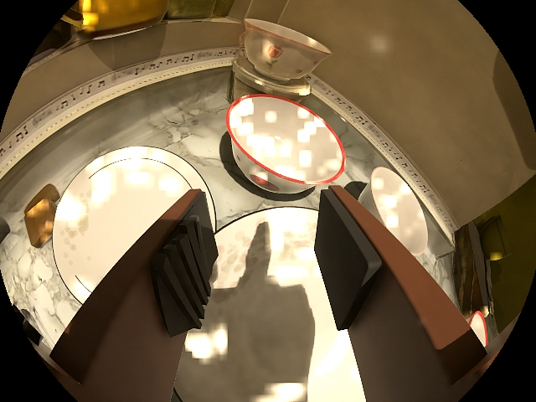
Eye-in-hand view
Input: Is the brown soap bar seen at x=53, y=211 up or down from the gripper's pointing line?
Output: down
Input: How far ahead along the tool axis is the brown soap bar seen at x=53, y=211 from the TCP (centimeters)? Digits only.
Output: 2.3
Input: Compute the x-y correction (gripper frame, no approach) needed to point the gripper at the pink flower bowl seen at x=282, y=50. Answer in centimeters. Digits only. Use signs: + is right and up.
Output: 1.6, 10.7
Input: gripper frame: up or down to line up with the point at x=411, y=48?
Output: up
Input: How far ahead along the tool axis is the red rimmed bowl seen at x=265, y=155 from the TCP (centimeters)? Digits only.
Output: 15.3
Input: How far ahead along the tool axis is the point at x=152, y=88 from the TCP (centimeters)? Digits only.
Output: 12.9
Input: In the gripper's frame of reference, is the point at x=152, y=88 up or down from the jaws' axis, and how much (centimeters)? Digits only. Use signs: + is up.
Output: 7.8
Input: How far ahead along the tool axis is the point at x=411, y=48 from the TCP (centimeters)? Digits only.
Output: 14.9
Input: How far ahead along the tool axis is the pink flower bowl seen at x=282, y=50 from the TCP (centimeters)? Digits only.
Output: 13.9
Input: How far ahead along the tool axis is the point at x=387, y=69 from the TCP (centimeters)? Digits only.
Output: 17.9
